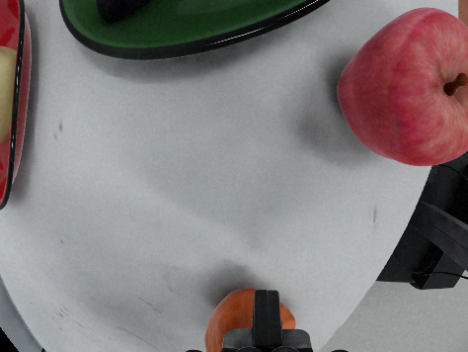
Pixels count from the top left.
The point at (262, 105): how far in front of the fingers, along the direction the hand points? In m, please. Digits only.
0.035
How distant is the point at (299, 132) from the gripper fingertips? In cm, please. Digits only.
9.6
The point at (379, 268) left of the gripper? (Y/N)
N.
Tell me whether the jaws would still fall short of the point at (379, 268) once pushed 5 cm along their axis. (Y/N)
N.
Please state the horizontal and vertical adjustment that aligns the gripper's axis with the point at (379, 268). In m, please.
right: 0.086, down: 0.014
